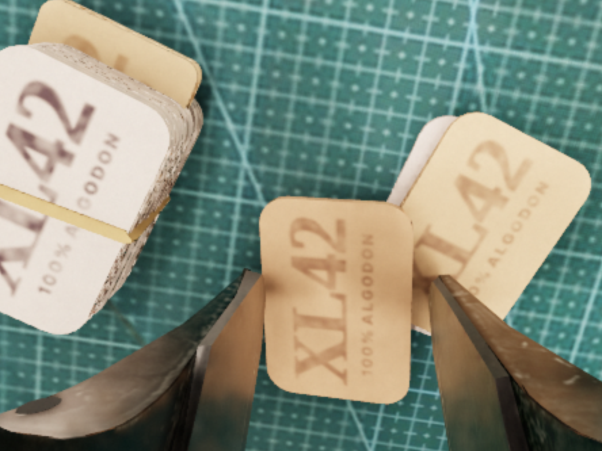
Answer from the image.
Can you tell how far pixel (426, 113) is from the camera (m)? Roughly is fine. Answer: about 0.13 m
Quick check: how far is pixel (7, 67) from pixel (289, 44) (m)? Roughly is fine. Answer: about 0.06 m
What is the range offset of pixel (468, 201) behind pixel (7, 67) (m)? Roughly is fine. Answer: about 0.03 m
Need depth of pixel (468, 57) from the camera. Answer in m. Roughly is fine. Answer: about 0.13 m
